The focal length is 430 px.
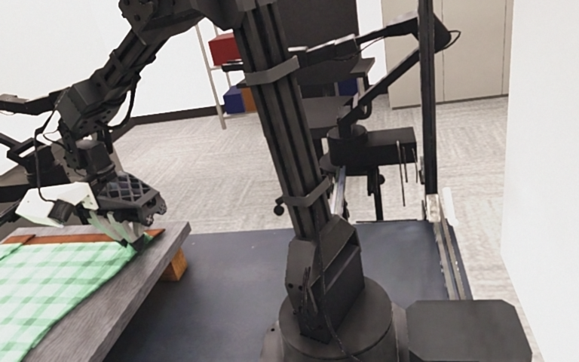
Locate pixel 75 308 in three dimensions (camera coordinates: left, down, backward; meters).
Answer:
(0.294, 0.176, -0.589)

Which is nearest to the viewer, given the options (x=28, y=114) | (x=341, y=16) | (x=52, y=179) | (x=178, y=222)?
(x=178, y=222)

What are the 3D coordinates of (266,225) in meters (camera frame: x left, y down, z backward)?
(0.120, 0.233, -2.225)

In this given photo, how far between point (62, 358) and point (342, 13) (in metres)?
2.03

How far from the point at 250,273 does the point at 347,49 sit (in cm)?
48.0

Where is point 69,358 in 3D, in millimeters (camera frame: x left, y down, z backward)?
(261, 211, -509)

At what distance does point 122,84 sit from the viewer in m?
0.47

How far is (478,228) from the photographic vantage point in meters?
1.89

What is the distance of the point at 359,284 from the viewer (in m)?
0.47

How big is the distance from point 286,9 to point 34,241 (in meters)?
1.85

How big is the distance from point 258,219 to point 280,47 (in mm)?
1974

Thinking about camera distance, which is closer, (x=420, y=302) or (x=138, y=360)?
(x=420, y=302)

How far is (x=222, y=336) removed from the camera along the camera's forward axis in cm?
60.9

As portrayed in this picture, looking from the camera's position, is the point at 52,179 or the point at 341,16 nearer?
the point at 52,179

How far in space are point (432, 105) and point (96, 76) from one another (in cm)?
46.8

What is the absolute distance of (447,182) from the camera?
7.465 feet

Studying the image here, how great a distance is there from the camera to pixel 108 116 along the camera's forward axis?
0.54 m

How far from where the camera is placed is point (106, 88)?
46.3cm

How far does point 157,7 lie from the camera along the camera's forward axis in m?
0.33

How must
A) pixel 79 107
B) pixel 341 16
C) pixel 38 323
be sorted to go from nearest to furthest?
pixel 79 107
pixel 38 323
pixel 341 16

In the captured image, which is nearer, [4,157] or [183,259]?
[183,259]

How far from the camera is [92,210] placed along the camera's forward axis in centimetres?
61.8

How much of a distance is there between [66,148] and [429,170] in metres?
0.55
